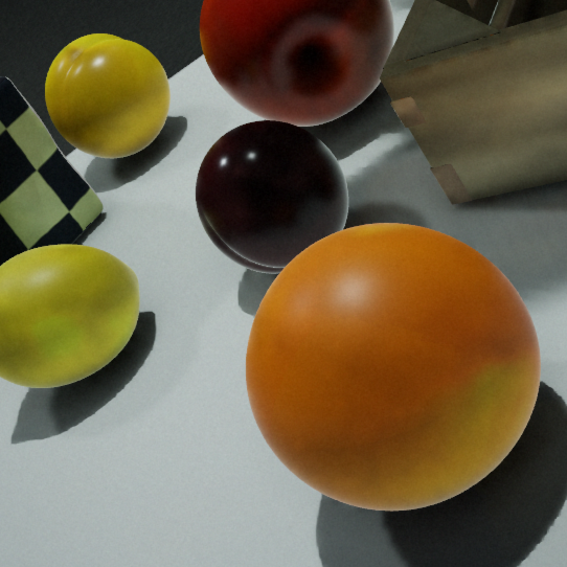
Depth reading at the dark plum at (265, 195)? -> 0.371 m
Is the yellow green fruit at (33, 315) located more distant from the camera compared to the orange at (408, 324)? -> Yes
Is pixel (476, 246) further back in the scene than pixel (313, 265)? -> Yes
